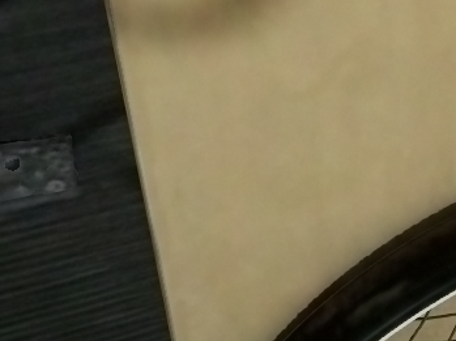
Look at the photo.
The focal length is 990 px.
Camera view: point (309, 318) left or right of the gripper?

left

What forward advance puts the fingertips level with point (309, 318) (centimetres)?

13.5

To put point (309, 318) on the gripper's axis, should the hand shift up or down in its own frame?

down

